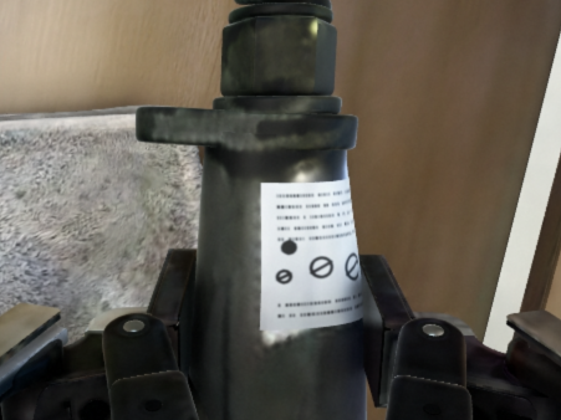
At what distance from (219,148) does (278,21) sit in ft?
0.10

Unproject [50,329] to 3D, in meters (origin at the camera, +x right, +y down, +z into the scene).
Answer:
(-0.042, 0.022, 0.111)

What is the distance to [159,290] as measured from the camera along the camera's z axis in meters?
0.13

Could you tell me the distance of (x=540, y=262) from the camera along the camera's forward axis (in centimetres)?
26.3

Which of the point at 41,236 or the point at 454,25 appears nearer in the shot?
the point at 41,236

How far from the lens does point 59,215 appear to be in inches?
12.98

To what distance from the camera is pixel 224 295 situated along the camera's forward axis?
0.14m

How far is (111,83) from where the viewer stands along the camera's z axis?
34.1 cm

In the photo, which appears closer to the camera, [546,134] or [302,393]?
[302,393]

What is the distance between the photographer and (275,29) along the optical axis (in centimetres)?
13.1

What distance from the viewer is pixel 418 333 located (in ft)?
0.38

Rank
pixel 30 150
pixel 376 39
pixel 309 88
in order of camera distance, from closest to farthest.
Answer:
pixel 309 88 < pixel 30 150 < pixel 376 39

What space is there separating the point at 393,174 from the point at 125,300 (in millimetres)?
175

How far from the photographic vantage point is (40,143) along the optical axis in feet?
1.05

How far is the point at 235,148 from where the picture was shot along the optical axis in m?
0.13

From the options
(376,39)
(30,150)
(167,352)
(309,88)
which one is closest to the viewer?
(167,352)

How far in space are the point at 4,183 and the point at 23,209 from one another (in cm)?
1.7

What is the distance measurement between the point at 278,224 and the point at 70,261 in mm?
232

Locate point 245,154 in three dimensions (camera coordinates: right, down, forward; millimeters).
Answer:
(-8, -12, 133)

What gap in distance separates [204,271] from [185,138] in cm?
3.1

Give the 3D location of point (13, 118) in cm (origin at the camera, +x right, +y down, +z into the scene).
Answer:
(-14.5, -5.0, 32.5)

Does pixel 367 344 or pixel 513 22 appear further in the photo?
pixel 513 22

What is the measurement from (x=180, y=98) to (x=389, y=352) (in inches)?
9.97
